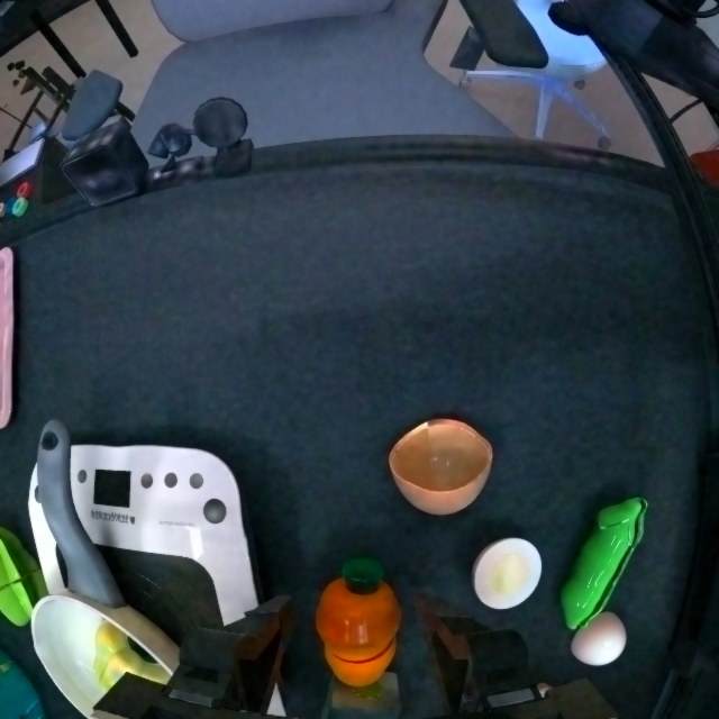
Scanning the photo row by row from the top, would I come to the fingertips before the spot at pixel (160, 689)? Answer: Yes.
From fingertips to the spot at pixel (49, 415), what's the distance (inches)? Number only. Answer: 9
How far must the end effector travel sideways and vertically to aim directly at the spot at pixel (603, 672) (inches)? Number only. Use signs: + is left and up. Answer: [-7, -4]
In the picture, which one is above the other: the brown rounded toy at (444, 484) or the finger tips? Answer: The brown rounded toy at (444, 484).
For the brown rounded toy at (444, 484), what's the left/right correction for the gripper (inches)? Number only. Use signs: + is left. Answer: -2
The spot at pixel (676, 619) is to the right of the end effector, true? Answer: Yes.
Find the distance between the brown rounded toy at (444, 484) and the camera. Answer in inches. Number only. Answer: 7
